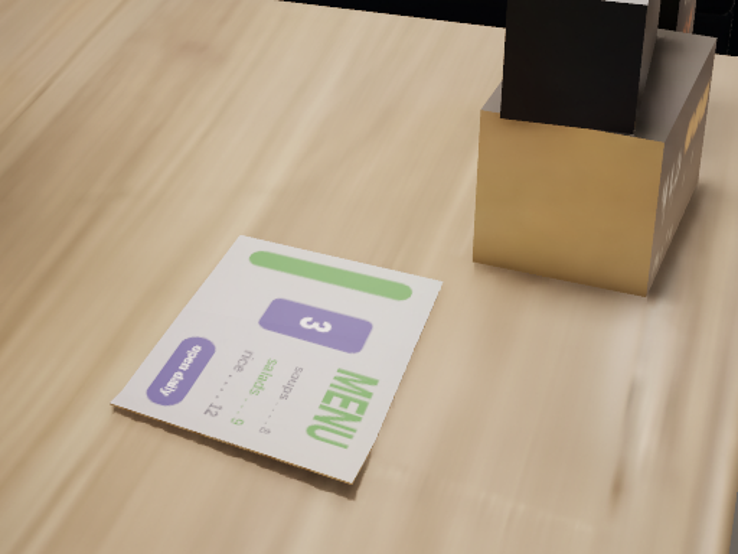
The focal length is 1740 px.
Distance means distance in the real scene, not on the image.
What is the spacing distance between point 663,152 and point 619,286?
0.292 ft

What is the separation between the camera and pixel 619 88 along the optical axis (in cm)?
92.5

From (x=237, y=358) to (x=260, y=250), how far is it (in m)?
0.112

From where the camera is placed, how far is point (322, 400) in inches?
35.01

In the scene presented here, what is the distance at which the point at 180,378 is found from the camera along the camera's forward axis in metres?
0.903

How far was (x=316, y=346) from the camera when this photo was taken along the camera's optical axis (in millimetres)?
930

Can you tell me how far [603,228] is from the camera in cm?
96.8

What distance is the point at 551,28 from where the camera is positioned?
916 millimetres

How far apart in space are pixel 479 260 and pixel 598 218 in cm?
7.9

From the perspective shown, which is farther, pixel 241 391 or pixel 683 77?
pixel 683 77

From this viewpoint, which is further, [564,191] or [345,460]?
[564,191]

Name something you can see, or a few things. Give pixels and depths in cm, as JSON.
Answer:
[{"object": "white printed sheet", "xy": [309, 355], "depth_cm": 92.3}]

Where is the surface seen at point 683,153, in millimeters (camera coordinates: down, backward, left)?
(-71, -1010, -182)

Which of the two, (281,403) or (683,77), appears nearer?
(281,403)

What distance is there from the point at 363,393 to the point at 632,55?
0.740 ft

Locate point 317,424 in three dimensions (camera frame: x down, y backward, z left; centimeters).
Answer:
(7.4, -87.1, 2.6)

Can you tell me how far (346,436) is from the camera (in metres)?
0.863

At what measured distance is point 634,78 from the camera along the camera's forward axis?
920 mm
